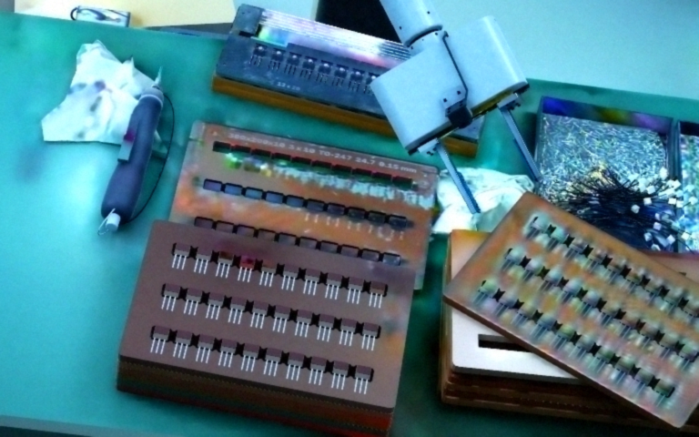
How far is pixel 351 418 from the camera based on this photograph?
243.2cm

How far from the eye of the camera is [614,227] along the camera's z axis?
2.67 metres

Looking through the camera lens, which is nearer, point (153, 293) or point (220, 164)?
point (153, 293)

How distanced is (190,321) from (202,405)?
0.09 meters

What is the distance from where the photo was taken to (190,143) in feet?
8.85

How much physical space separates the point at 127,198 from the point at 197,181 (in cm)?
10.2

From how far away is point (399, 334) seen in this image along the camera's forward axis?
8.130ft

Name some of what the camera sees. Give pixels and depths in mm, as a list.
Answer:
- dark grey slotted plate (258,76): 2755 mm
- dark brown tray (177,399): 2450 mm
- dark grey electric screwdriver (113,205): 2583 mm
- white rag (91,102): 2726 mm

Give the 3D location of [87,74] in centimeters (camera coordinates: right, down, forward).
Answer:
(-31.8, -17.6, 274.3)

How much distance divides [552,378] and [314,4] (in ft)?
2.73

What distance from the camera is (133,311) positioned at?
244.8 centimetres

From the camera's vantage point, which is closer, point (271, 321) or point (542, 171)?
point (271, 321)

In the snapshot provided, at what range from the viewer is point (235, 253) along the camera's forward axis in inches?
99.33

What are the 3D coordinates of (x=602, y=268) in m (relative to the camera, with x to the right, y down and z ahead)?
(0.287, 0.056, 2.557)

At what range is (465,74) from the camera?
257.3cm

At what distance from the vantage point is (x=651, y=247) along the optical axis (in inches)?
104.58

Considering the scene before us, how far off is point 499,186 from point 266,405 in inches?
17.99
